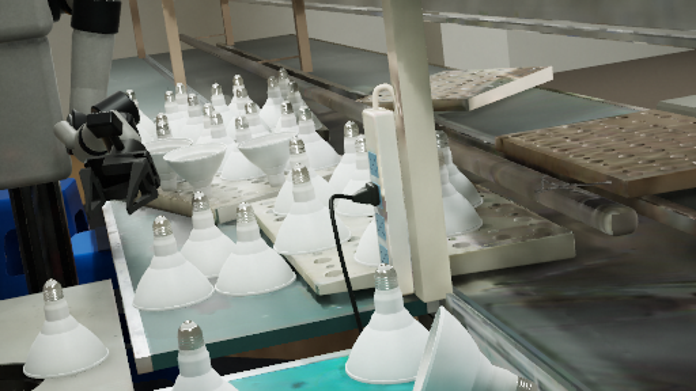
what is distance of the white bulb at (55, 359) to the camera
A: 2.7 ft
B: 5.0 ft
B: 5.0 ft
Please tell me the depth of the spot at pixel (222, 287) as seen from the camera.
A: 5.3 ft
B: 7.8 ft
A: 5.3 ft
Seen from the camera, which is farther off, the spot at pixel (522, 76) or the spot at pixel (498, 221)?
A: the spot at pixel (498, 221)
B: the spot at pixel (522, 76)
B: the spot at pixel (522, 76)
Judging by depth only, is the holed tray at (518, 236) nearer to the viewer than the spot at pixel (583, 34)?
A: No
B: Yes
B: Yes
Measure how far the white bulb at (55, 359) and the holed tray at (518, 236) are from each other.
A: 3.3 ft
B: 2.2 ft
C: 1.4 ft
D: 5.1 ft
B: 2.2 ft
